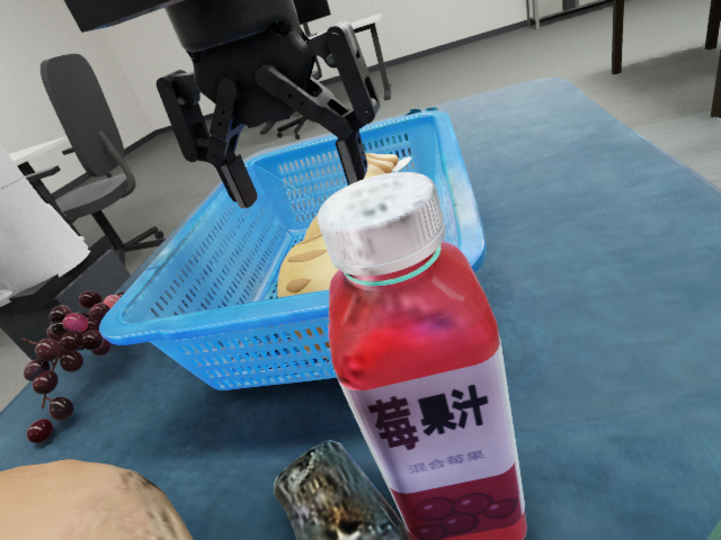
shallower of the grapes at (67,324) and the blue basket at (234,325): the blue basket
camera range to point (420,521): 19cm
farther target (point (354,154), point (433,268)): point (354,154)
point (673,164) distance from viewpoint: 46cm
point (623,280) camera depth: 34cm
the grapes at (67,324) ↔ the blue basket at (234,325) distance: 24cm
